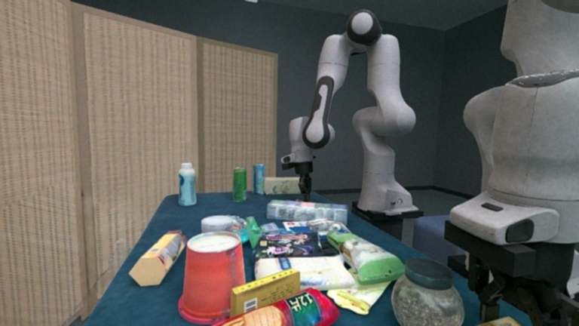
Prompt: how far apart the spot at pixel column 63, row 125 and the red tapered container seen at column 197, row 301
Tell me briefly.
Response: approx 139.0 cm

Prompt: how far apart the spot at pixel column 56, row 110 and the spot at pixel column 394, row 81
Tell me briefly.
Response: approx 152.5 cm

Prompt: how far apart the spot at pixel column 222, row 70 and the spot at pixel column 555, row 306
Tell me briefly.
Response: approx 198.0 cm

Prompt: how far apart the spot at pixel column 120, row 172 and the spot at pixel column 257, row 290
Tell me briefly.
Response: approx 149.3 cm

